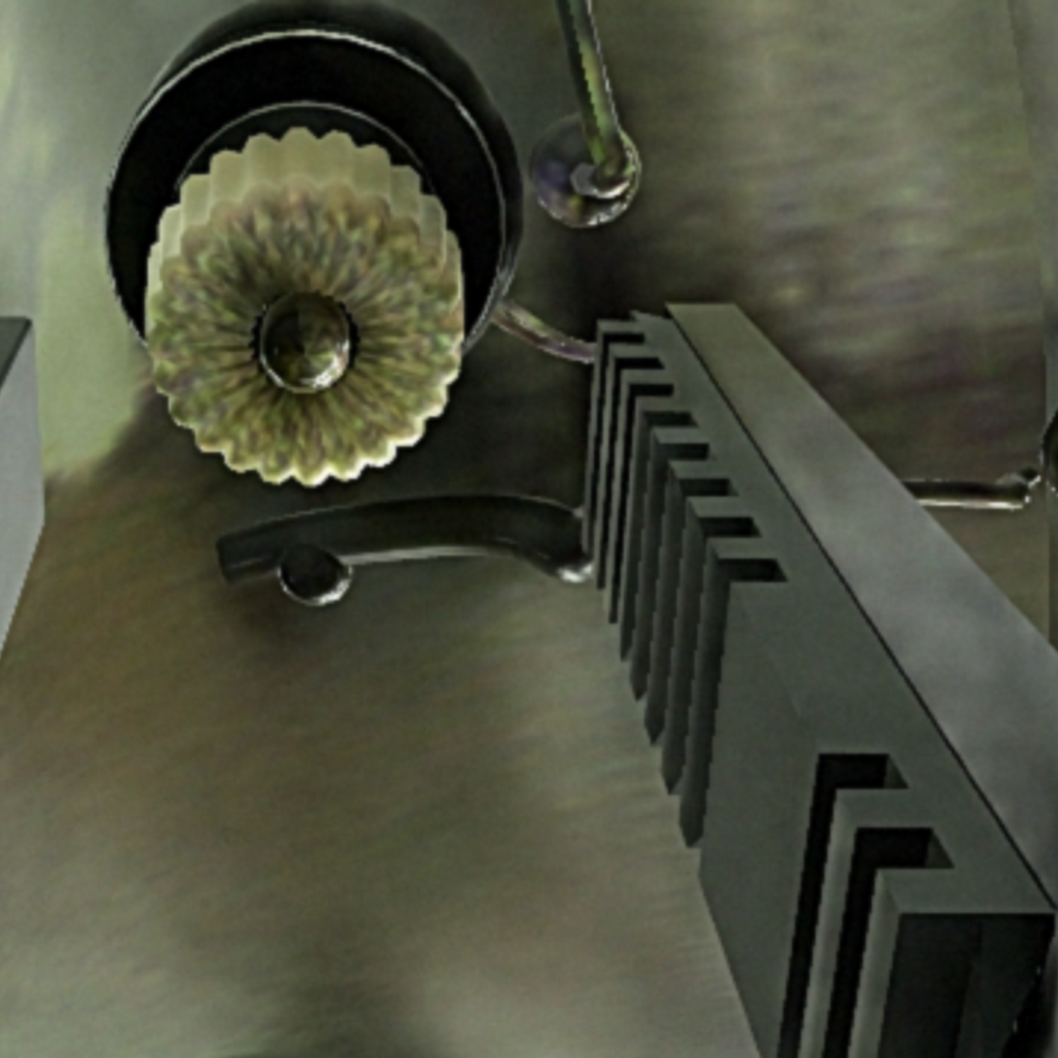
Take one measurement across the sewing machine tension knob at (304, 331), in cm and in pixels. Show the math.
Real span ~ 1.9 cm
Edge pixels: (304, 127), (304, 483)
Apparent span = 483 - 127 = 356 px
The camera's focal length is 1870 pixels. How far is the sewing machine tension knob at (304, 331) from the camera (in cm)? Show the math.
Depth = focal length * real span / apparent span = 1870 * 1.9 / 356 = 10.0 cm
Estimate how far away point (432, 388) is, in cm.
10.0
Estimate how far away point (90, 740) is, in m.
0.14
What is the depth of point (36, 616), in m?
0.13
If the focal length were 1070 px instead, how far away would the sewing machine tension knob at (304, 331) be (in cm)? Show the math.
Depth = focal length * real span / apparent span = 1070 * 1.9 / 356 = 5.7 cm
